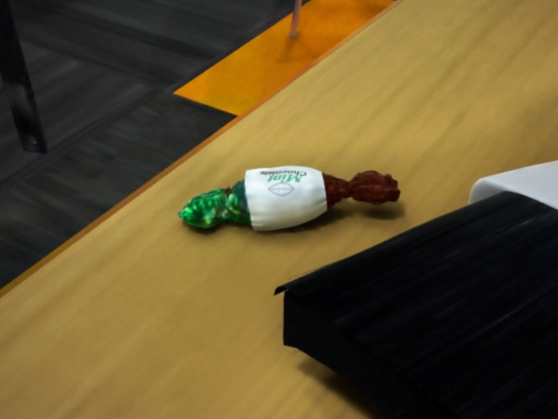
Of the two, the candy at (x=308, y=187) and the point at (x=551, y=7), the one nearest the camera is the candy at (x=308, y=187).
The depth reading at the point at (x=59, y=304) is 8.9 inches.
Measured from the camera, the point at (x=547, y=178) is 8.6 inches away.
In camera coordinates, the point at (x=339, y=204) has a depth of 10.0 inches.
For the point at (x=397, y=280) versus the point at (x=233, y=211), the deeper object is the point at (x=233, y=211).
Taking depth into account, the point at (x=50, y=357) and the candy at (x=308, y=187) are 3.1 inches apart.
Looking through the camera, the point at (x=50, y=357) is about 8.3 inches away.
